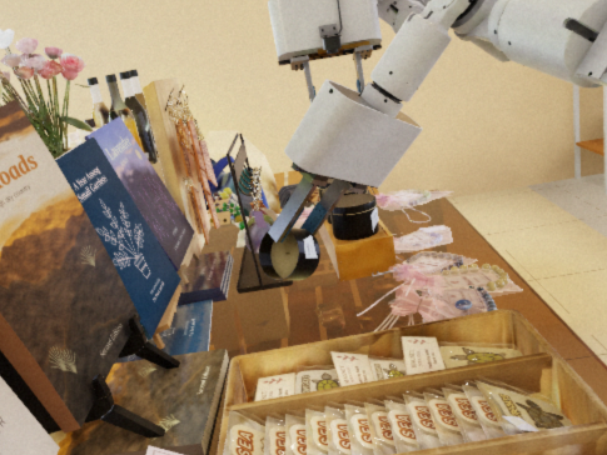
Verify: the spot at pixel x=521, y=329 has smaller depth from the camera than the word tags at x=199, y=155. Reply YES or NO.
YES
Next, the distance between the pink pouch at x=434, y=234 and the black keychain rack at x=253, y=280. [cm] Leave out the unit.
27.0
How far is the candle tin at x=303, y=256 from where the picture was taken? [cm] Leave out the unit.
70.6
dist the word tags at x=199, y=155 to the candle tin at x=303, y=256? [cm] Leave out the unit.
32.3
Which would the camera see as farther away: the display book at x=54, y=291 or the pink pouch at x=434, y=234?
pink pouch
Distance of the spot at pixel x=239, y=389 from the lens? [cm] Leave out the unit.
54.4
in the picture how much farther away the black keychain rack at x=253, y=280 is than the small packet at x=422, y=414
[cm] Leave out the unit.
40.6
